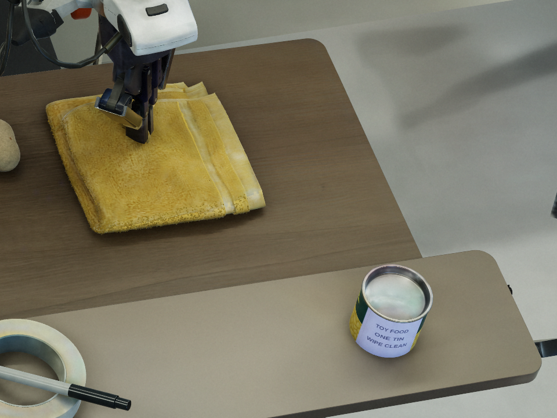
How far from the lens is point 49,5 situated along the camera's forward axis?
2715 mm

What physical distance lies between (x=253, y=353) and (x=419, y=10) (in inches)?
62.69

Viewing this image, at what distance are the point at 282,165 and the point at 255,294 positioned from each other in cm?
31.1

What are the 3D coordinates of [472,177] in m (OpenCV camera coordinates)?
(0.265, -0.042, 3.913)

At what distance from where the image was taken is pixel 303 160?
2919 millimetres

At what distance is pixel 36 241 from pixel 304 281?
0.29m

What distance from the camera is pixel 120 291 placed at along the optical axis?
2.76 meters

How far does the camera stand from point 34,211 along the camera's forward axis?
9.206ft

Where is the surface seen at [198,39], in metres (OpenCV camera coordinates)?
(-0.111, -0.235, 3.983)

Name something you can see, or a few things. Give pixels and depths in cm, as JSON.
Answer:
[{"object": "black gray marker", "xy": [32, 382], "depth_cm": 247.9}, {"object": "beige potato", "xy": [1, 147], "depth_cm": 280.8}, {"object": "yellow towel", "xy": [195, 175], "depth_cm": 284.1}, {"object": "food can", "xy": [393, 313], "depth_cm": 258.0}]

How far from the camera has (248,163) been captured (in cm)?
286.0

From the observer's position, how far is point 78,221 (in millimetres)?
2809

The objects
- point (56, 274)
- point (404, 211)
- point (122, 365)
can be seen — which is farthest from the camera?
point (404, 211)

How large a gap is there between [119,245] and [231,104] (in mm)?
234

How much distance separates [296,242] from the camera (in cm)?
284.6

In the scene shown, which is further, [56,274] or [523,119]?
[523,119]

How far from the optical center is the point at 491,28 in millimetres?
4107

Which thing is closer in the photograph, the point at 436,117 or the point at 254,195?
the point at 254,195
